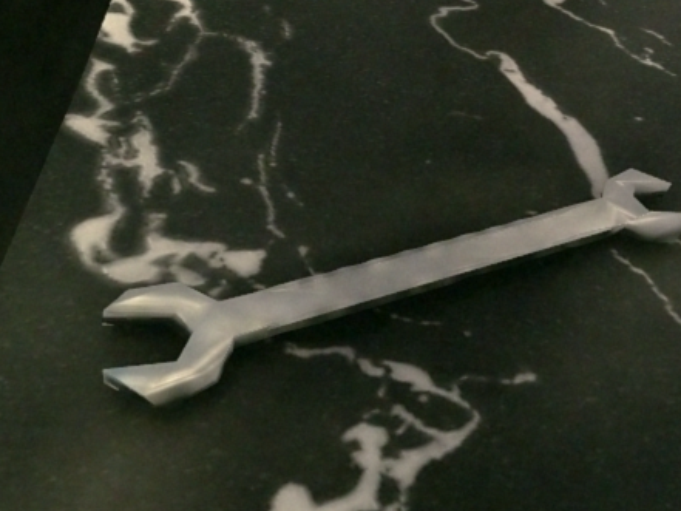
Query: If I'm looking through this camera, how far away is the spanner at [323, 301] in inches? Roughly is fine. Return JSON.
Result: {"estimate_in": 5}
Query: If I'm looking through this camera, how far away is point [348, 142] in inches? Roughly is fine. Return JSON.
Result: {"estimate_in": 6}
Query: If I'm looking through this camera, how far away is point [675, 195] in inches? Roughly is fine. Return JSON.
Result: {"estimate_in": 6}
